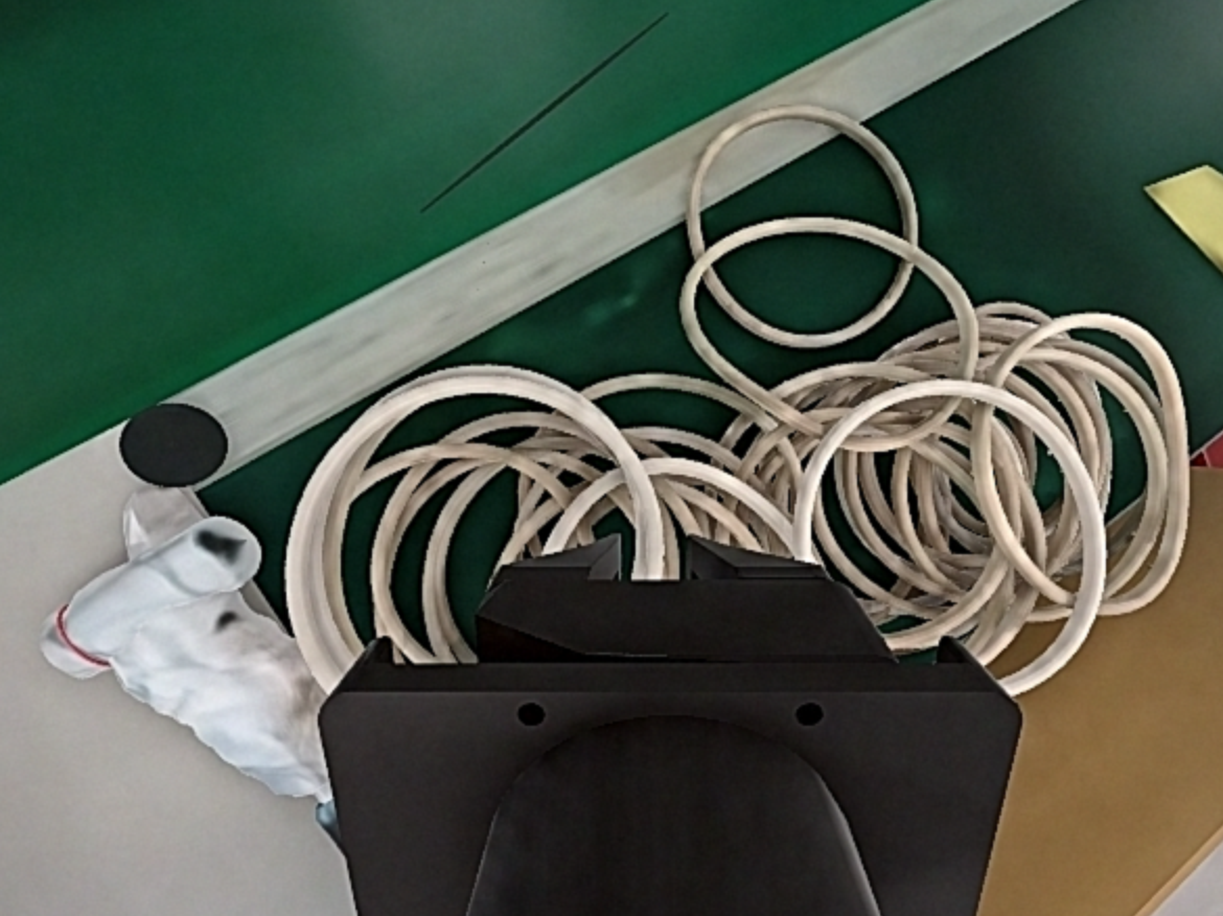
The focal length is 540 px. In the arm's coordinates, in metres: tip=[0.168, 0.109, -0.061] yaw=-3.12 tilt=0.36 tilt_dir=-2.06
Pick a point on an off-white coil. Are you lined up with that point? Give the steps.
Off-white coil: at (613, 440)
Where the gripper would land: (640, 540)
Gap right in the picture ≈ -0.009 m
Gap up in the picture ≈ 0.039 m
Picture right, in the arm's axes = (cos(yaw), sin(yaw)) = (cos(-3.12), sin(-3.12)) = (-1.000, -0.022)
Picture up, in the arm's axes = (-sin(yaw), cos(yaw)) = (0.022, -1.000)
Move = gap right × picture right + gap up × picture up = -0.009 × (-1.000, -0.022) + 0.039 × (0.022, -1.000) = (0.010, -0.039) m
Target = tip + move = (0.168, 0.109) + (0.010, -0.039) = (0.178, 0.070) m
Distance to move = √(0.010² + (-0.039)²) = 0.040 m
Lined up (within 0.02 m)? 0.040 ≥ 0.02, so no
